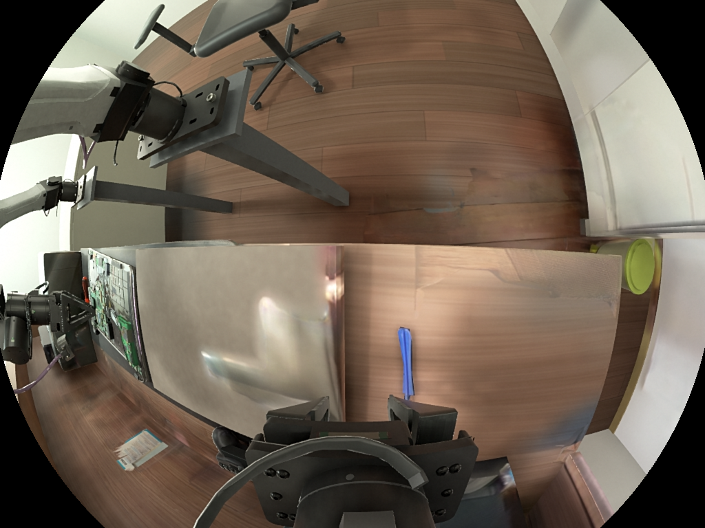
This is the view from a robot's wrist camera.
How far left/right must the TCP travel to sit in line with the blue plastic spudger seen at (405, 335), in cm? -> right by 4.2 cm
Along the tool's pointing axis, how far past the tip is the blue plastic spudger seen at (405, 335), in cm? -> 3.8 cm
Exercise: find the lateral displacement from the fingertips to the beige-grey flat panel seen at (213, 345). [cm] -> left by 17.0 cm
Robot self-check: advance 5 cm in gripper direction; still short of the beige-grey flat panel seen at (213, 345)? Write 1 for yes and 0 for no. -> 1
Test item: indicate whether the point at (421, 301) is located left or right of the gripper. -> right
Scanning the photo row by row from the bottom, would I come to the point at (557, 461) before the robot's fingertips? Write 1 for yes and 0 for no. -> 1
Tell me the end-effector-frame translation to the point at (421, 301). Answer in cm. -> right by 5.6 cm / up by 7.8 cm / forward by 3.6 cm
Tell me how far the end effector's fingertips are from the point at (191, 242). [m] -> 0.275 m
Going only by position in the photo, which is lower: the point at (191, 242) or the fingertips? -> the fingertips
